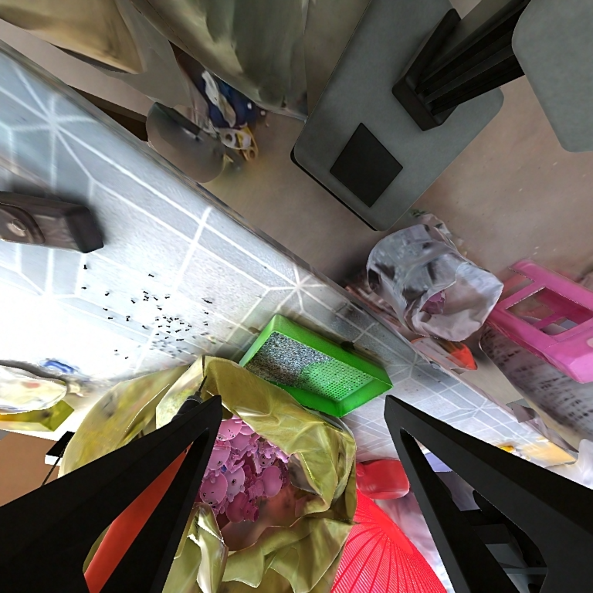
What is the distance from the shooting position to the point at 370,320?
282mm

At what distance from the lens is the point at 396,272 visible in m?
0.767

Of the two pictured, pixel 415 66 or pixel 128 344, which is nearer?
pixel 128 344

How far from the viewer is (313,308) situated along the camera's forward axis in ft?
0.883

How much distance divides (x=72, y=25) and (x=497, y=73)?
61.0 centimetres

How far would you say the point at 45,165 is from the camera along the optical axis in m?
0.175

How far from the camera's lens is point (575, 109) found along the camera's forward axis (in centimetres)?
17.4

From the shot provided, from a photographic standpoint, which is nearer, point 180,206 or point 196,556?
point 180,206

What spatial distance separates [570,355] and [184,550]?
1362 millimetres

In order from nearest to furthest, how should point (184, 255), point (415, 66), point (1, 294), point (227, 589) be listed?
1. point (184, 255)
2. point (1, 294)
3. point (227, 589)
4. point (415, 66)

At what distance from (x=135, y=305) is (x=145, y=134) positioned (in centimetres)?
61.1

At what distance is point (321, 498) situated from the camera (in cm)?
40.5

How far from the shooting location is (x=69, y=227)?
18.1cm

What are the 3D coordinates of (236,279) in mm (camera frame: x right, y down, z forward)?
(-82, -24, 245)

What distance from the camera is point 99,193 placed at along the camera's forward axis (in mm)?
189

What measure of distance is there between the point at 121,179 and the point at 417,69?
68.0 cm

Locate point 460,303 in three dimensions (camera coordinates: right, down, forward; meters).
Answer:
(0.681, 0.027, 0.746)
